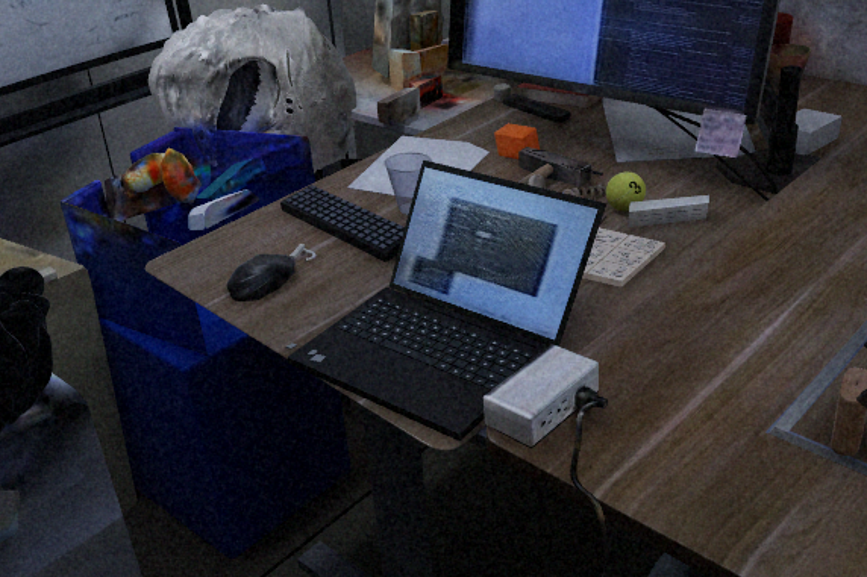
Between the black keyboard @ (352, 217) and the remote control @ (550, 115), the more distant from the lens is the remote control.
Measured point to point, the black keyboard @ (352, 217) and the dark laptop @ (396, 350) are 0.4 metres apart.
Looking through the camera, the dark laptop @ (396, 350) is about 1.3 metres away.
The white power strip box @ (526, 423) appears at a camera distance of 1.1 metres.
